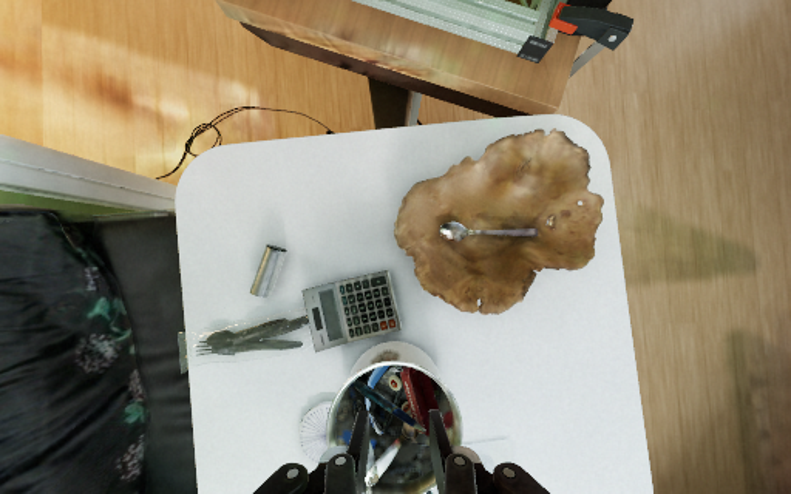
### In the eye-in-hand camera, how far vertically is the silver spoon at (x=456, y=229) from the gripper's approach line in cm? Roughly is fine. Format: JSON Count down as positive.
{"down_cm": -16}

### Closer to the TCP: the grey calculator at (x=354, y=315) or the grey plastic cutlery at (x=238, y=335)? Format: JSON
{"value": "grey calculator"}

### how much further forward from the gripper tips to the silver cylinder at (x=269, y=257)
Give it in cm. Roughly is fine. Format: JSON
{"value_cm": 23}

